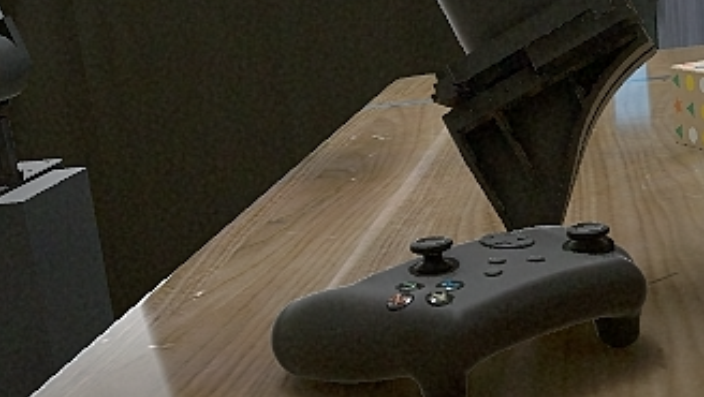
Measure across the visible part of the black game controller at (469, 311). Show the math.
Physical size ≈ 14.3 cm
Endpoints: (296, 375), (628, 254)
Size in pixels = sqrt((628 - 296)^2 + (375 - 254)^2) = 353 px
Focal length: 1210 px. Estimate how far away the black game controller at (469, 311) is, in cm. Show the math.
Depth = focal length * physical size / size in pixels = 1210 * 14.3 / 353 = 49.0 cm
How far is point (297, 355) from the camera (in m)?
0.498
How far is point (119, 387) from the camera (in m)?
0.543
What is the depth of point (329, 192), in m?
0.885
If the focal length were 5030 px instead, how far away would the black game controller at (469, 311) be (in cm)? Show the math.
Depth = focal length * physical size / size in pixels = 5030 * 14.3 / 353 = 203.8 cm
